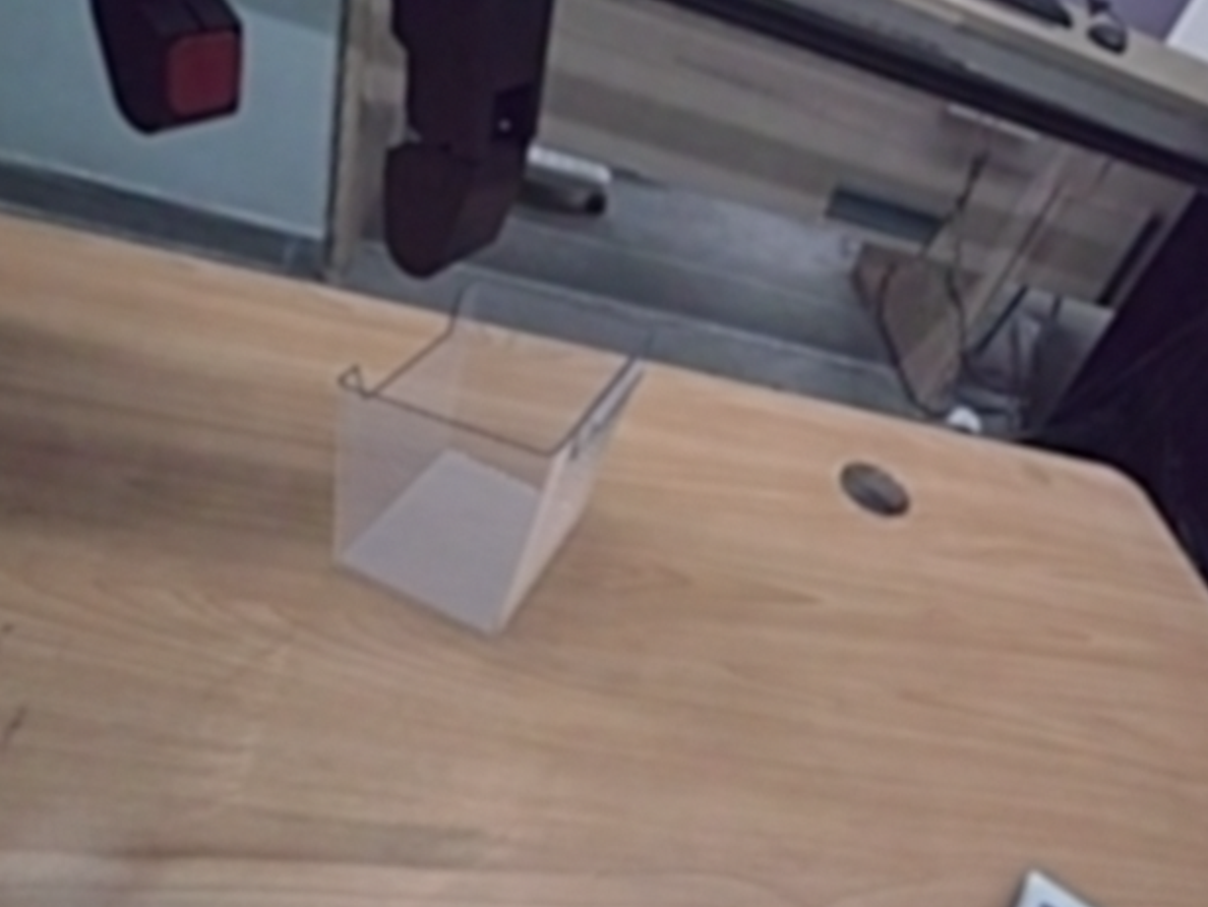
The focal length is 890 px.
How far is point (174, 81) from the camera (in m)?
0.334
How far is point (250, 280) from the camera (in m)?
0.514
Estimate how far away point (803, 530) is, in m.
0.510
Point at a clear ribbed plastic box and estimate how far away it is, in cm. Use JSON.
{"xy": [486, 512], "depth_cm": 33.6}
